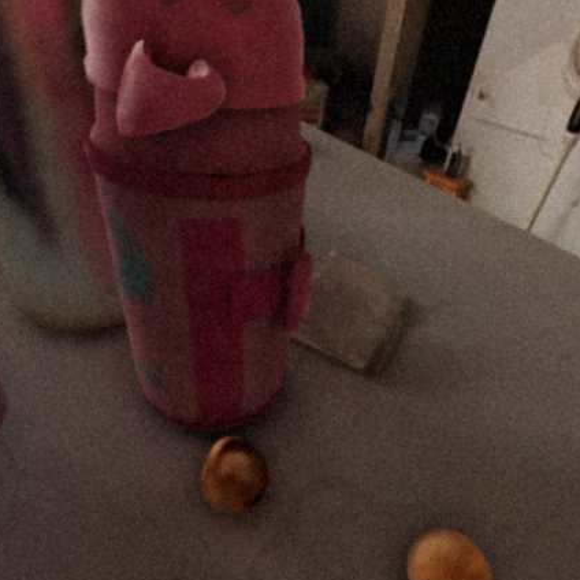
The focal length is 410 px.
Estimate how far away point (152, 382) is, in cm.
20.5
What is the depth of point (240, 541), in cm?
18.3
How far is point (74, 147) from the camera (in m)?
0.21
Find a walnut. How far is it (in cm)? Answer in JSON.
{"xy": [450, 556], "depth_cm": 16.6}
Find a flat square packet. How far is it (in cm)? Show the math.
Pixel: (352, 313)
Edge pixels: (334, 356), (373, 269)
Apparent size = sqrt((373 - 334)^2 + (356 - 269)^2) = 95 px
Real size ≈ 7.2 cm
Depth = focal length * real size / apparent size = 410 * 7.2 / 95 = 31.1 cm
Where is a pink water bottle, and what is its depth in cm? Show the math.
Pixel: (194, 278)
Edge pixels: (112, 258), (308, 254)
Apparent size = sqrt((308 - 112)^2 + (258 - 254)^2) = 196 px
Real size ≈ 8.3 cm
Depth = focal length * real size / apparent size = 410 * 8.3 / 196 = 17.4 cm
